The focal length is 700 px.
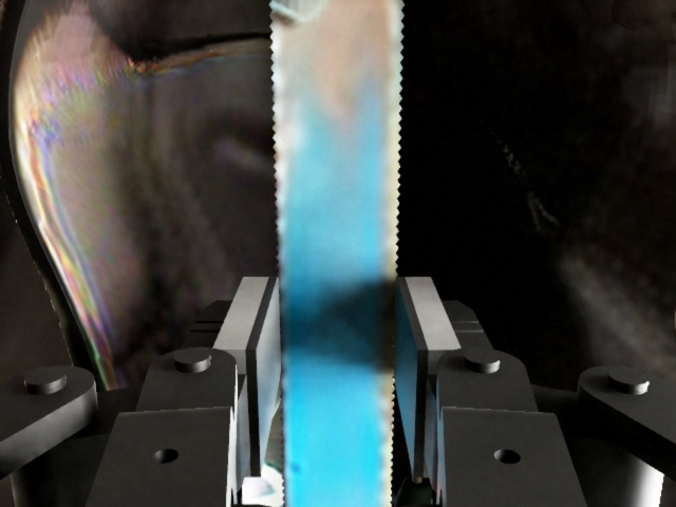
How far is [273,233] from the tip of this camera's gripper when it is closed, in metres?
0.054

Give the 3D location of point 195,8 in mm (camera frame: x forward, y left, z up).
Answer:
(163, 33, 57)

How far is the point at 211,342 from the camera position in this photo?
117mm

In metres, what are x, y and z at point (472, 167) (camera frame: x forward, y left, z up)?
(0.178, -0.034, 0.022)

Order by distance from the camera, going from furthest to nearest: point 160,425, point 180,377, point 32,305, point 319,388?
1. point 32,305
2. point 319,388
3. point 180,377
4. point 160,425

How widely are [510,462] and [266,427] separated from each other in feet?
0.193

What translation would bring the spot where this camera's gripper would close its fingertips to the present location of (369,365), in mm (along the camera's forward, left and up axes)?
(8, -7, -7)

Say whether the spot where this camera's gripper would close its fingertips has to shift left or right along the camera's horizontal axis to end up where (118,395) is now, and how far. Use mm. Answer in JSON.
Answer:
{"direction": "left", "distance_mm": 31}

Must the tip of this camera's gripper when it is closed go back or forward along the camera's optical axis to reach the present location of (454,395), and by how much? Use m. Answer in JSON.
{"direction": "back", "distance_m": 0.047}

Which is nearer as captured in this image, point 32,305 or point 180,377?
point 180,377

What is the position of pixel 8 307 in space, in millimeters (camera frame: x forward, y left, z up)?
(193, 90, -15)

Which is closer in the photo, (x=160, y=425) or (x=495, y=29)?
(x=160, y=425)

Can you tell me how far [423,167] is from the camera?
178 millimetres

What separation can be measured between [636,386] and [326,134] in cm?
7.0

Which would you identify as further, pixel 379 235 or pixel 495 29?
pixel 495 29

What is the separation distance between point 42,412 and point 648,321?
0.347 ft

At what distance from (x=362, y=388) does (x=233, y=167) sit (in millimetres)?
67

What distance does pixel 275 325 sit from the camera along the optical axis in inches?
5.25

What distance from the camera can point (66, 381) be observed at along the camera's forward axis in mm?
93

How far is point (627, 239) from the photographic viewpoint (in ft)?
0.462

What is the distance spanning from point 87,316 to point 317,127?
5.4 cm

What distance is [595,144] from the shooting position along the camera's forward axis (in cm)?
16.4

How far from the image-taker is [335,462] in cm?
15.2

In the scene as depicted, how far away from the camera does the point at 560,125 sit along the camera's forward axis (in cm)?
17.3

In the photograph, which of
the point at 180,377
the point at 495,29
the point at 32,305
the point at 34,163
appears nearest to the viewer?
the point at 180,377

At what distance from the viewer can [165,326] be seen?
0.159 meters

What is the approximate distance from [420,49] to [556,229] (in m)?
0.055
